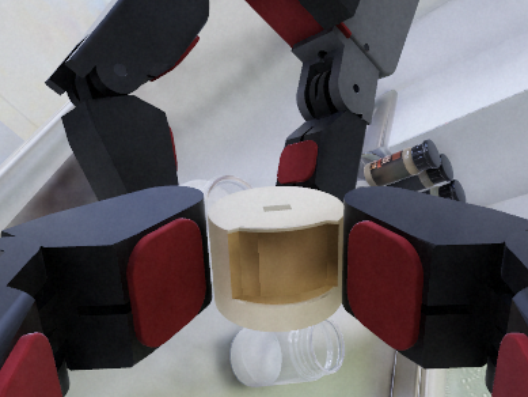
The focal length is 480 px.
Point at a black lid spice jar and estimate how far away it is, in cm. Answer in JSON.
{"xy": [388, 174], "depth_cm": 66.7}
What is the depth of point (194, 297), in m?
0.152
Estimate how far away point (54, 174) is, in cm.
35.1
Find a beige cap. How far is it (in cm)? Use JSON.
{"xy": [249, 230], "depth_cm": 14.8}
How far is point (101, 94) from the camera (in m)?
0.220
